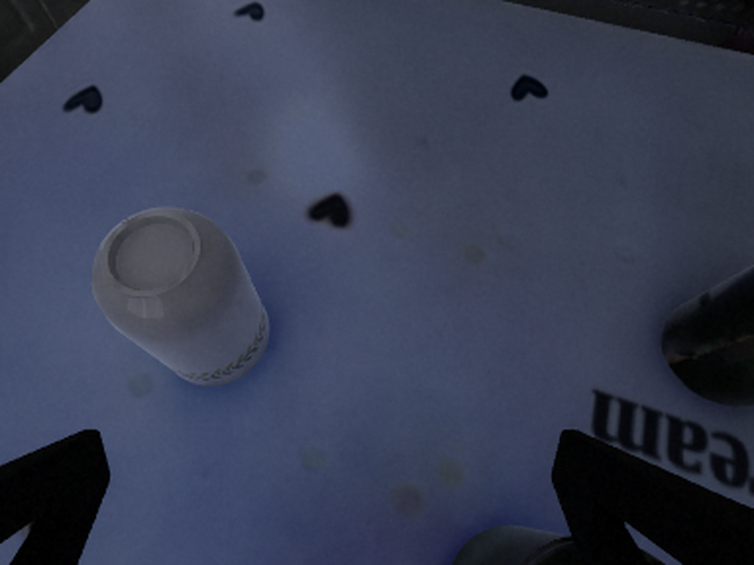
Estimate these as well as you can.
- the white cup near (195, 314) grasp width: 2.2 inches
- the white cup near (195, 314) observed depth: 6.6 inches
